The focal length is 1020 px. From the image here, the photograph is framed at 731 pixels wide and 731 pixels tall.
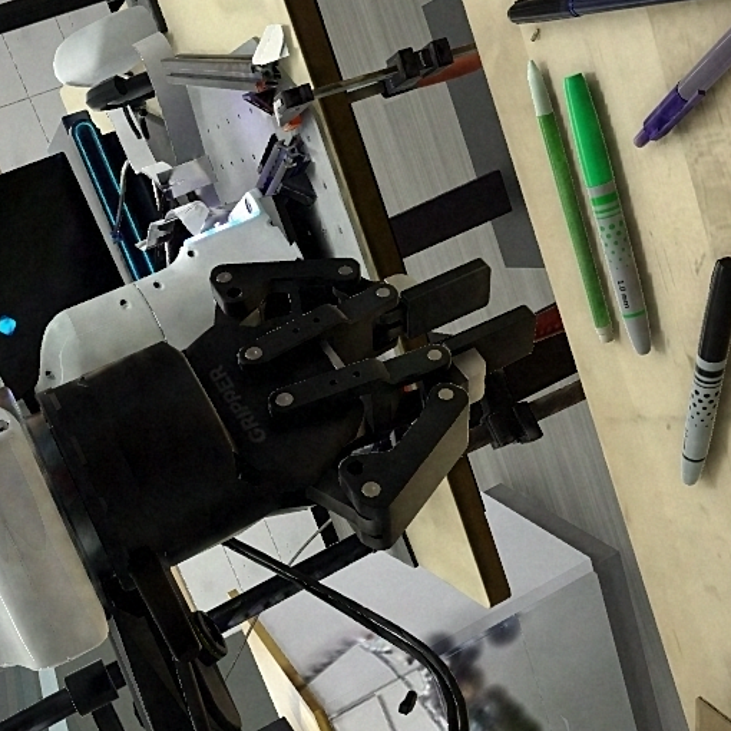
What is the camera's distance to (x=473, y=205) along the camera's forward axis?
2.094 metres

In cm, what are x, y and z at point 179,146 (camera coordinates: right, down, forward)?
(-20.2, -23.7, 111.3)

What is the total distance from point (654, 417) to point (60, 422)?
0.321 metres

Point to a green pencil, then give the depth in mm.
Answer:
(591, 274), 515 mm

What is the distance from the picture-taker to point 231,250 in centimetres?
91.2

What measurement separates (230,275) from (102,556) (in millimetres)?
125

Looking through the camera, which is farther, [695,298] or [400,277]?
[695,298]

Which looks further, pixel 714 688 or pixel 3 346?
pixel 3 346

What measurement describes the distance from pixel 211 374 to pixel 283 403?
3.5 centimetres

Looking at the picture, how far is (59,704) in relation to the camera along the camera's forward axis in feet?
3.221

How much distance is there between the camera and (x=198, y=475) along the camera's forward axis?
1.064 feet

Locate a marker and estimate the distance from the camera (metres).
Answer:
(701, 383), 0.458 metres

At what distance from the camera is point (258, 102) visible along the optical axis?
34.29 inches

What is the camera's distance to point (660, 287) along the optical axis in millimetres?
479

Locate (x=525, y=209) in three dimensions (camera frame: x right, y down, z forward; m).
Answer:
(0.322, -0.313, 2.082)

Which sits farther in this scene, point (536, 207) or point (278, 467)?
point (536, 207)

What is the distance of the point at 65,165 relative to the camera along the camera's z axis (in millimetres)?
1284

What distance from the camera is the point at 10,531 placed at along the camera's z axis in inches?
10.15

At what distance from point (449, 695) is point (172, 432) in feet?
0.718
